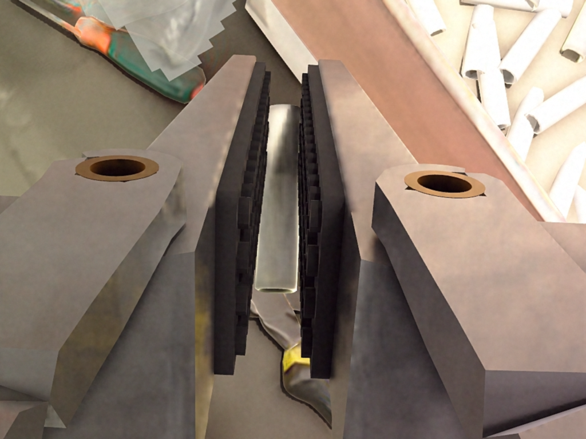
The camera depth at the white sleeve at (535, 38) is 7.8 inches.
The camera depth at the surface at (377, 173) is 2.6 inches.
The camera depth at the surface at (205, 390) is 2.4 inches.
The camera depth at the surface at (126, 71) is 13.1 inches.
